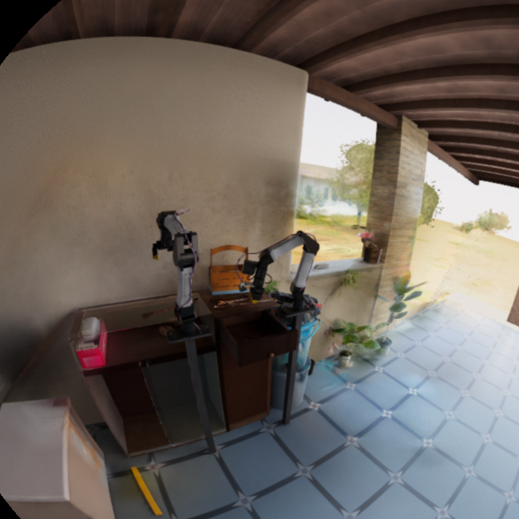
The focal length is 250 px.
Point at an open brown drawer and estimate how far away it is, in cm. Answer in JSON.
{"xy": [245, 352], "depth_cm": 111.3}
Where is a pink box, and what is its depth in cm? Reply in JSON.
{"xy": [91, 349], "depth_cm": 91.6}
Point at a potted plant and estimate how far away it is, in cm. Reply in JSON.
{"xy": [353, 338], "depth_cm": 228.2}
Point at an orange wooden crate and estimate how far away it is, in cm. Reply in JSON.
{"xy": [226, 277], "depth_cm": 148.1}
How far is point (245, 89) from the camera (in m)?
1.257
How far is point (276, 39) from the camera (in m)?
1.150
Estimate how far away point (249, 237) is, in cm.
166.6
